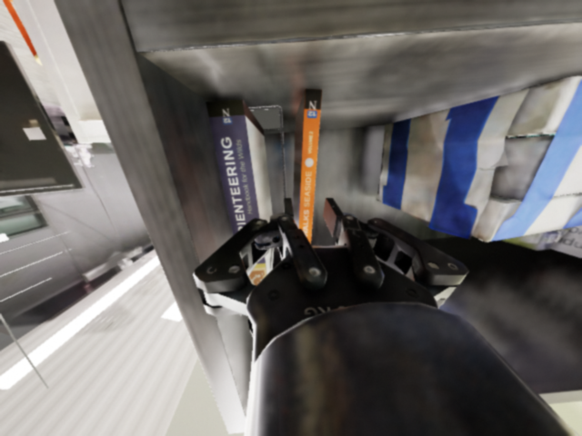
**Question:** how much do we shift the wrist sideways to center the fingers on the thick book at pixel (x=241, y=180)
Use meters. Roughly is fine. Tell me briefly.
**Answer:** Roughly 0.07 metres left for the thick book at pixel (x=241, y=180).

**Question:** how much do we shift the wrist sideways to center the fingers on the spot at (x=484, y=155)
Use meters. Roughly is fine. Tell me briefly.
**Answer:** Roughly 0.24 metres right for the spot at (x=484, y=155).

**Question:** how much do we shift the wrist sideways to center the fingers on the spot at (x=508, y=177)
Use meters. Roughly is fine. Tell me briefly.
**Answer:** Roughly 0.27 metres right for the spot at (x=508, y=177).

**Question:** how much do we shift the wrist sideways to center the fingers on the clear bookend
Use meters. Roughly is fine. Tell me briefly.
**Answer:** Roughly 0.04 metres left for the clear bookend.

**Question:** how much do we shift the wrist sideways to center the fingers on the spot at (x=228, y=222)
Use meters. Roughly is fine. Tell me briefly.
**Answer:** Roughly 0.08 metres left for the spot at (x=228, y=222).

**Question:** How far away from the fingertips is the orange paperback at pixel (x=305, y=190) (meters)? Roughly is fine. Tell me briefly.
**Answer:** That's about 0.02 metres.

